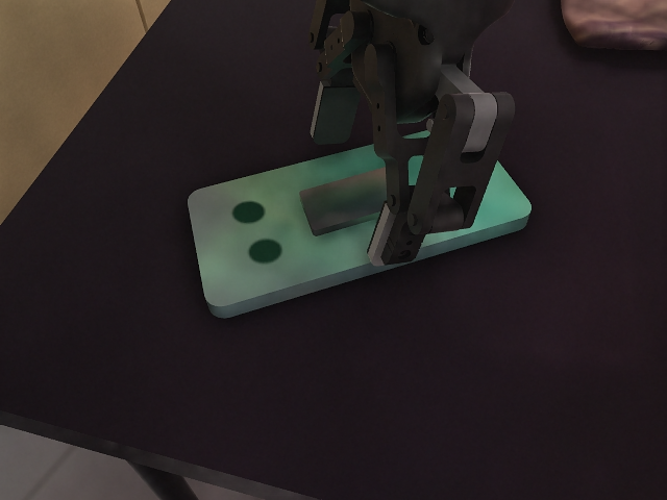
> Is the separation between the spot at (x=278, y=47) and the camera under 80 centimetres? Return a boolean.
True
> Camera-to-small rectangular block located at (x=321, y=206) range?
Around 32.3 centimetres.
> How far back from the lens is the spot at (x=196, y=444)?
Around 26.3 centimetres.
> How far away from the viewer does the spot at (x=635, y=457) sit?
Around 25.3 centimetres.
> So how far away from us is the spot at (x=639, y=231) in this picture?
Around 32.7 centimetres.
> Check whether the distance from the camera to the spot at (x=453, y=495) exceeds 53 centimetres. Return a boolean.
False
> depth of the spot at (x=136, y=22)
Around 76.4 centimetres.
